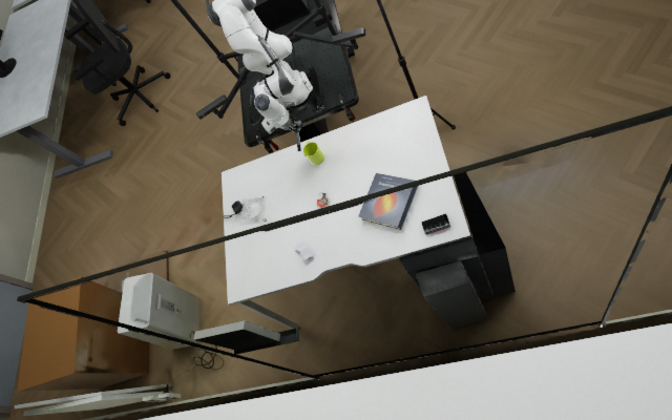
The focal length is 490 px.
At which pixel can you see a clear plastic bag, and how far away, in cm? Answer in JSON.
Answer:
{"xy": [250, 211], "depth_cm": 254.6}

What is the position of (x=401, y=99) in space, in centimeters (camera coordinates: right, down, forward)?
(45.9, -77.4, 340.9)

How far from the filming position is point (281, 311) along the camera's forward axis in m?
3.091

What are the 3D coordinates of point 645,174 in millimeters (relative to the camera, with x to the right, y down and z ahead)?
(1656, -188, 2613)

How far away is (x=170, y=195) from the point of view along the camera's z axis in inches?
152.27

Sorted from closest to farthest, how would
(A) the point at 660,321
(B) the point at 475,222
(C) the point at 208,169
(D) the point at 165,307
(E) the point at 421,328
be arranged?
(B) the point at 475,222
(A) the point at 660,321
(E) the point at 421,328
(D) the point at 165,307
(C) the point at 208,169

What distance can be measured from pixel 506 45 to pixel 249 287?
2.327 metres

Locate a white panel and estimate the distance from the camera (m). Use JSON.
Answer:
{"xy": [118, 392], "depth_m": 2.740}

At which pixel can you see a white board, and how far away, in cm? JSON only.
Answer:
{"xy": [85, 402], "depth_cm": 264.5}

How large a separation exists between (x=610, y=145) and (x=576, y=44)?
75.6 centimetres

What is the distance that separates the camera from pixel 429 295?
2.054 m

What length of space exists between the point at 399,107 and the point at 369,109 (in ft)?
3.315

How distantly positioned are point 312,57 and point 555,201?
63.06 inches

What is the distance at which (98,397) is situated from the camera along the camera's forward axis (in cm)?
262.6

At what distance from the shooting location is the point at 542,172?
2.826 meters

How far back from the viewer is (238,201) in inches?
101.49

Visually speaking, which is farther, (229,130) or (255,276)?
(229,130)

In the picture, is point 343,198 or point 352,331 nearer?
point 343,198

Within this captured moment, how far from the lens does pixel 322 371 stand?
9.305 ft

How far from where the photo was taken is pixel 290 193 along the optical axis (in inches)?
99.15
